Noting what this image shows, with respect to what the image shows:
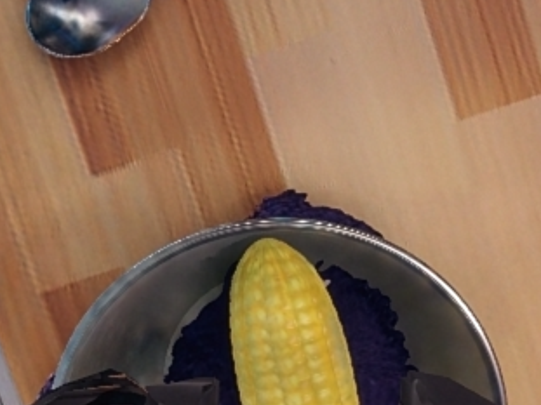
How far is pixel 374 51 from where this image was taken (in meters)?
0.26

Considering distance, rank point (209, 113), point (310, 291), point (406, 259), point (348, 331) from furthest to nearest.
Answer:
point (209, 113), point (348, 331), point (310, 291), point (406, 259)

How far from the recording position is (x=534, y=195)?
25.6 centimetres

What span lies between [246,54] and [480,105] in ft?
0.25

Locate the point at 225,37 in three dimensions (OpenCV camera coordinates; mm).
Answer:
(-14, -52, 260)

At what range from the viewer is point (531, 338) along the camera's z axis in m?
0.26

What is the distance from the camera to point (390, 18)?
25.7 cm

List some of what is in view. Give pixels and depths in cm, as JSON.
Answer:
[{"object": "blue handled metal spoon", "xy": [77, 2], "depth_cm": 25.9}, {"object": "yellow corn cob", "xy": [277, 360], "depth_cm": 21.1}]

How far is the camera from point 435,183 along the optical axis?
0.844 feet

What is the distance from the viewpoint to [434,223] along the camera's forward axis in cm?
25.7

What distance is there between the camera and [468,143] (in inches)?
10.11

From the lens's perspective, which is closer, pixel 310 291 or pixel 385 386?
pixel 310 291

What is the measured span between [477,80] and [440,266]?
0.198 ft

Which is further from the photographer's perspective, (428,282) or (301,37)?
(301,37)

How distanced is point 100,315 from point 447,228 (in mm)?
119

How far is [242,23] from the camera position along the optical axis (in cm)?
25.9

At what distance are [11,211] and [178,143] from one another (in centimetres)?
5.9

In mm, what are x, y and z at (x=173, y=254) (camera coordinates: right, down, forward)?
(-23, 13, 192)
